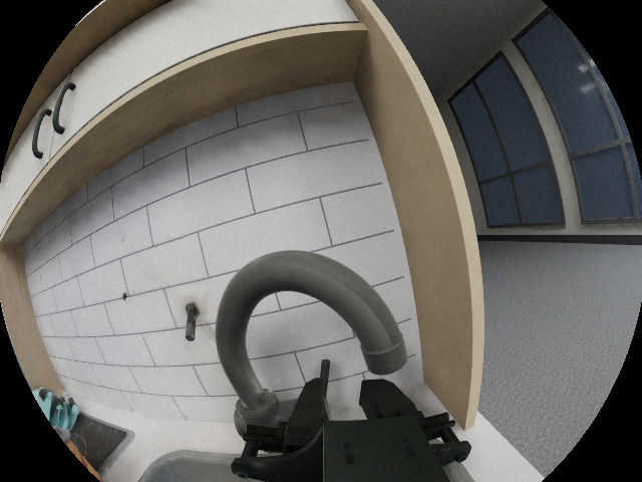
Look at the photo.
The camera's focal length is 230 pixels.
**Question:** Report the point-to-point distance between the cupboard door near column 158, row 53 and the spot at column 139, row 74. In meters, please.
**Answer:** 0.021 m

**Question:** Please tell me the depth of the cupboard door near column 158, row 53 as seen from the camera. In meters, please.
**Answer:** 0.093 m

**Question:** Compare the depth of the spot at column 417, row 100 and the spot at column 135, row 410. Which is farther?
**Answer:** the spot at column 135, row 410

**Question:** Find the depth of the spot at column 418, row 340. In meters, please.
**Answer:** 0.169 m

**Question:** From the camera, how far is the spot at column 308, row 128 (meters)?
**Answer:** 0.162 m

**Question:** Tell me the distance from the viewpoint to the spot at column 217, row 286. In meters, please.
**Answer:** 0.160 m

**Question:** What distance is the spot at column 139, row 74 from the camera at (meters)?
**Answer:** 0.092 m

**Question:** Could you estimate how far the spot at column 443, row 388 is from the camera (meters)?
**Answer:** 0.129 m

